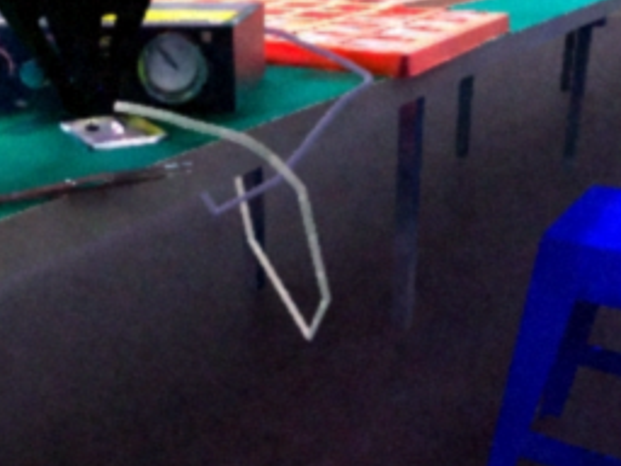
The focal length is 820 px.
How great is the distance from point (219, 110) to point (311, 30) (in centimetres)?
28.7

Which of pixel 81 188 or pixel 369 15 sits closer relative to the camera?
pixel 81 188

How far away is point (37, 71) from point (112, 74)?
5.3 cm

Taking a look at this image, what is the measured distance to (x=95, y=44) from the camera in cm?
51.3

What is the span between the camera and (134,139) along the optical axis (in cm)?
48.7

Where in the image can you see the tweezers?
(25, 195)

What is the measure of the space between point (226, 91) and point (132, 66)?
65 millimetres

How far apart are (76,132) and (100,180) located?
0.118 metres

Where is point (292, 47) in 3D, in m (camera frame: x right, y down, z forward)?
(-0.017, -0.165, 0.732)

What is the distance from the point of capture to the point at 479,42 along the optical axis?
0.861m

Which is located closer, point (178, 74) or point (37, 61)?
point (37, 61)

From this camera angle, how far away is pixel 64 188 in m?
0.397

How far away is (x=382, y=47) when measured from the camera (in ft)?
2.362

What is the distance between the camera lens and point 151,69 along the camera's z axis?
1.782 feet

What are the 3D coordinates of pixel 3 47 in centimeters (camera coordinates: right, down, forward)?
(-20.6, -12.4, 54.9)

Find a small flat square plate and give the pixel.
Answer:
(98, 139)

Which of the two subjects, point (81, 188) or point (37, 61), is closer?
point (81, 188)

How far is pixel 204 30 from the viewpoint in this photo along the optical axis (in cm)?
53.5

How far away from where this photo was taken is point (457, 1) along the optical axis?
48.26 inches
